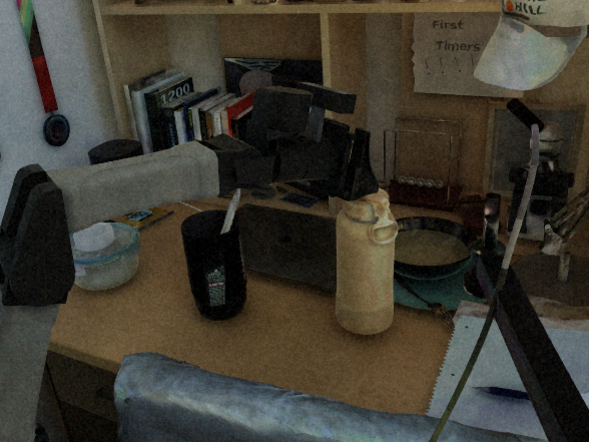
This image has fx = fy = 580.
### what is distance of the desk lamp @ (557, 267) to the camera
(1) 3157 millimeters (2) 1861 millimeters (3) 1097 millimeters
(3) 1097 millimeters

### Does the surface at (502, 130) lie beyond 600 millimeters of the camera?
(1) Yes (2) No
(1) Yes

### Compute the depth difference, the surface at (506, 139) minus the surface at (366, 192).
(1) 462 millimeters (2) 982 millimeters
(1) 462 millimeters

